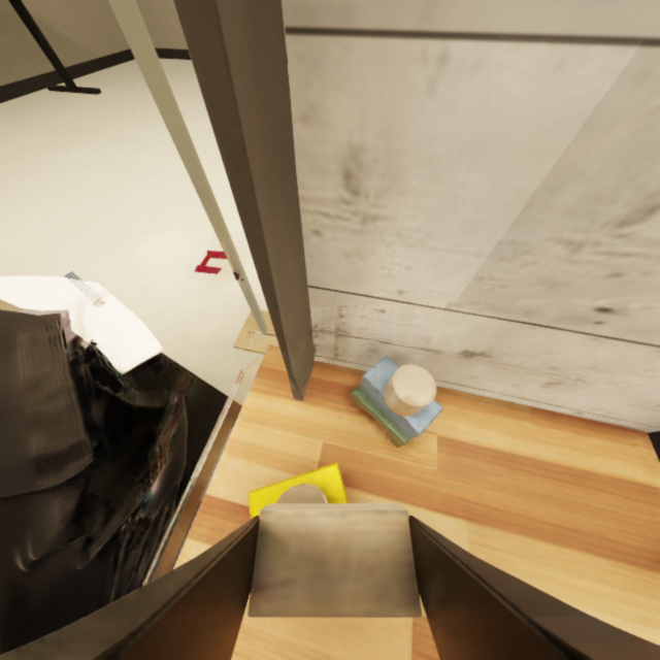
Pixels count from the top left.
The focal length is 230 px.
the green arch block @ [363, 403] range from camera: 20.6 cm.
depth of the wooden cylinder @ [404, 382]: 15.5 cm.
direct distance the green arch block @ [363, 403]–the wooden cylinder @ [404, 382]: 6.3 cm.
